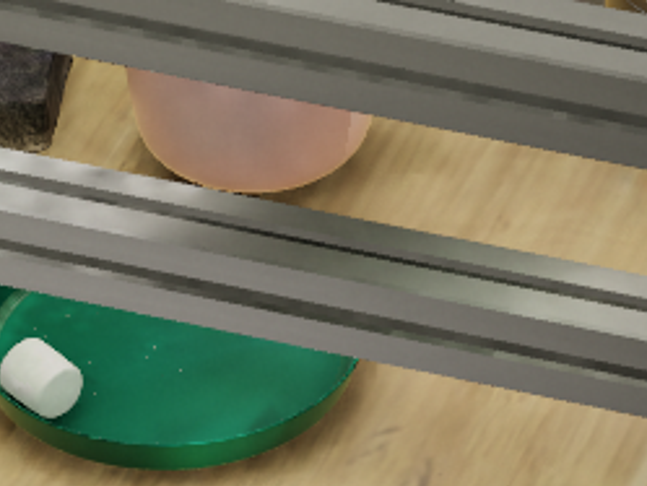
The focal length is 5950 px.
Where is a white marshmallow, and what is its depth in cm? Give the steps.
Pixel: (32, 367)
Edges: (7, 353), (72, 402)
Size in pixels = sqrt((72 - 7)**2 + (402 - 353)**2) = 81 px
Physical size ~ 3.7 cm
Depth = focal length * physical size / size in pixels = 5950 * 3.7 / 81 = 271.8 cm
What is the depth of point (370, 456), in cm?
271.4
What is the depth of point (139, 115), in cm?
286.9
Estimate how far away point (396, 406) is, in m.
2.74
